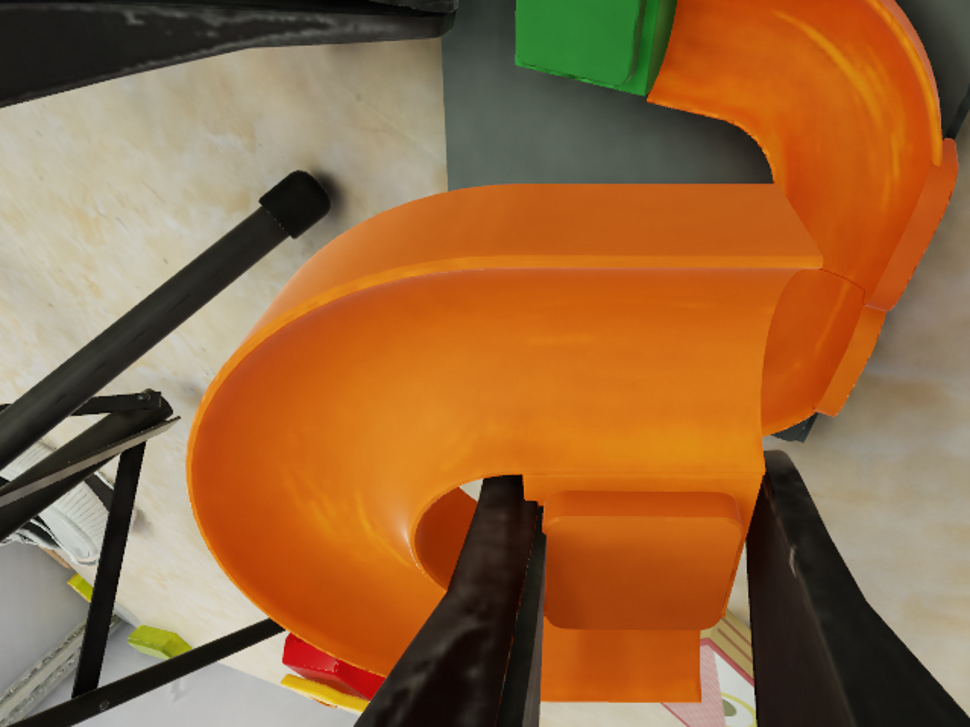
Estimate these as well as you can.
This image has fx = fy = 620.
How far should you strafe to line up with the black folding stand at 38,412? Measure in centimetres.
Left 17.8 cm
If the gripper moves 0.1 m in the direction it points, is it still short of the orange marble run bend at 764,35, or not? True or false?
False
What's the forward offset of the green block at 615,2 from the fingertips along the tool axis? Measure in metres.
0.071 m
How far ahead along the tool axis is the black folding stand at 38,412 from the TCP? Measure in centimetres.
8.3 cm
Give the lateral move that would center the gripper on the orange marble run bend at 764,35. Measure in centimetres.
Right 3.0 cm
